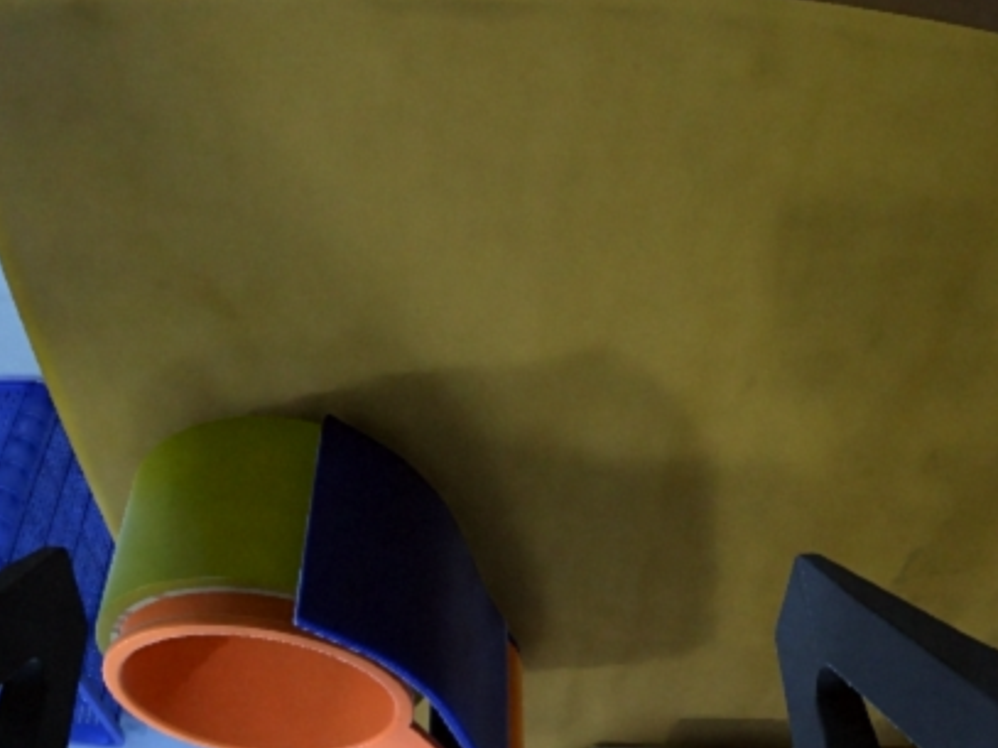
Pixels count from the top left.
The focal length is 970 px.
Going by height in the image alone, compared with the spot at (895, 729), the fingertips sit higher.
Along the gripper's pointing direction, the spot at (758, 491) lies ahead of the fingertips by 12.4 cm.
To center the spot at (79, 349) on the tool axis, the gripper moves 8.8 cm left and 1.8 cm down.
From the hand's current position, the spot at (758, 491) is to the right.
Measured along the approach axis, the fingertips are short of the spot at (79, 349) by 11.3 cm.
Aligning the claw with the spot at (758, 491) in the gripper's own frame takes 8.6 cm right and 7.2 cm down.
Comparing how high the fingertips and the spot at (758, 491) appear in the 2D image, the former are lower.
